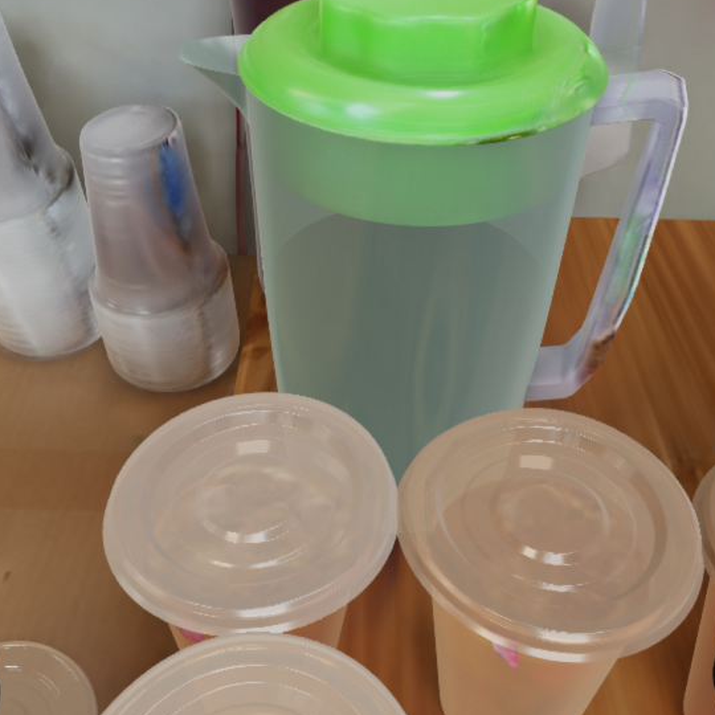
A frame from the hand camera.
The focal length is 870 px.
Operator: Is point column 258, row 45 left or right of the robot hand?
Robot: Left, no doubt.
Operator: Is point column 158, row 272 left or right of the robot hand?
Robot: Left, no doubt.
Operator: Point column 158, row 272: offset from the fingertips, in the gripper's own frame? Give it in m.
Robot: The gripper should go 0.103 meters left, 0.106 meters down and 0.410 meters forward.
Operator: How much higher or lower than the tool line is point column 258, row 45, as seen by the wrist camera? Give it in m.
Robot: 0.045 meters up.
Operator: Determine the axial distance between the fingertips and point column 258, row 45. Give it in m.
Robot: I'd say 0.242 meters.
